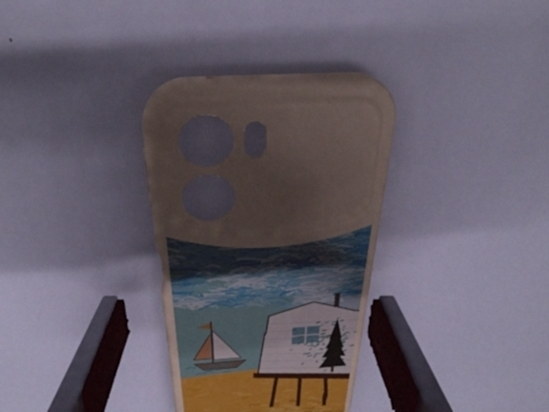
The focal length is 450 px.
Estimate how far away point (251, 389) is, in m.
0.193
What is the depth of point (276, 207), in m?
0.151
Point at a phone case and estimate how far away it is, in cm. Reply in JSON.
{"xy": [243, 347], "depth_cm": 18.1}
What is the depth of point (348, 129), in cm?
14.1
